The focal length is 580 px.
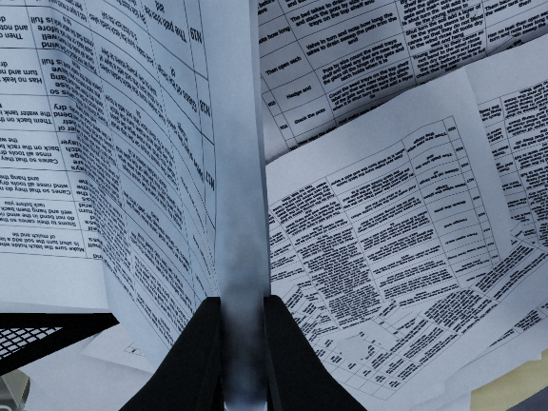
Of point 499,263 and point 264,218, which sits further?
point 499,263

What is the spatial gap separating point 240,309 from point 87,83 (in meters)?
0.12

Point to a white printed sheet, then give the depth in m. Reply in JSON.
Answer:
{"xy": [378, 199], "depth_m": 0.376}

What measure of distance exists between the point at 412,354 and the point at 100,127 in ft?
1.21

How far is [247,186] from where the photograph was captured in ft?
0.35

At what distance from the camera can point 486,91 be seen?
33.5 cm

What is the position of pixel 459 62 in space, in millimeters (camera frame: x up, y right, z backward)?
(82, 107, -331)

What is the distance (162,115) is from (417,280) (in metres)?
0.33

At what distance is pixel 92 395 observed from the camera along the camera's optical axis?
0.47 m

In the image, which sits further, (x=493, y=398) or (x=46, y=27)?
(x=493, y=398)

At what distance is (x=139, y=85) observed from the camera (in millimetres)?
159

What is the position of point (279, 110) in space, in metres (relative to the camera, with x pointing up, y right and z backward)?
(0.055, 0.003, -0.336)

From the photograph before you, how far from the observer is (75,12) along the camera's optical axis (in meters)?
0.18

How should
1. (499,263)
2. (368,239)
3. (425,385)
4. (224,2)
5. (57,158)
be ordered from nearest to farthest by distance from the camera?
(224,2), (57,158), (368,239), (499,263), (425,385)

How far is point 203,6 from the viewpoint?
9.9 cm

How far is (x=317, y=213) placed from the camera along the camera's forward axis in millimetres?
377

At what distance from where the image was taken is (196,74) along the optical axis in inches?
4.36

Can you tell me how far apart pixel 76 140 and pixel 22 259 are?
76 millimetres
